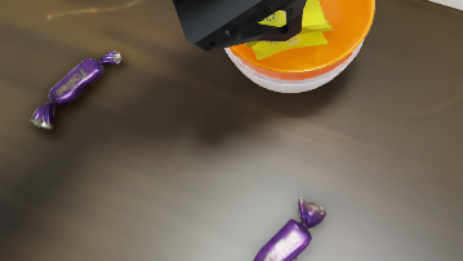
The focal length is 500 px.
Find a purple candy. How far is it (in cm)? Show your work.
Pixel: (283, 248)
Opposite edges: (268, 240), (292, 259)
Size in pixels = sqrt((292 - 268)^2 + (259 - 240)^2) = 31 px
Real size: about 2.2 cm
Distance from the camera = focal length * real size / size in pixels = 500 * 2.2 / 31 = 35.5 cm
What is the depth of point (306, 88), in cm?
37.9
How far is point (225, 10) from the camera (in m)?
0.255
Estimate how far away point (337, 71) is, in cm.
36.7
